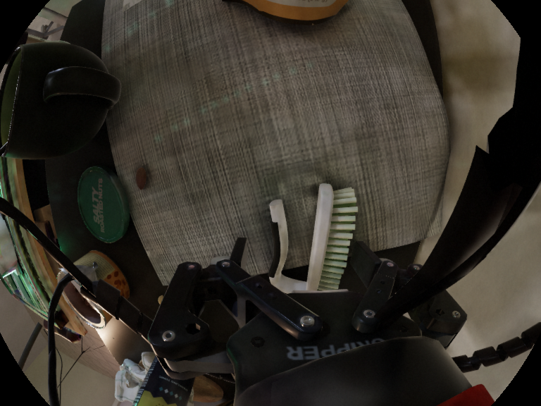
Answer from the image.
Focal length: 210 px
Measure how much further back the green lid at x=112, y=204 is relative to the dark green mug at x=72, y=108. My estimate is 79 mm.
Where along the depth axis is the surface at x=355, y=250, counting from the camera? It's roughly 151 mm from the lens.
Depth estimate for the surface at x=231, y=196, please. Somewhere near 172 mm.
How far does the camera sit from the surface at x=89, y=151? The depth is 164 mm.
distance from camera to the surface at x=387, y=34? Close to 126 mm.
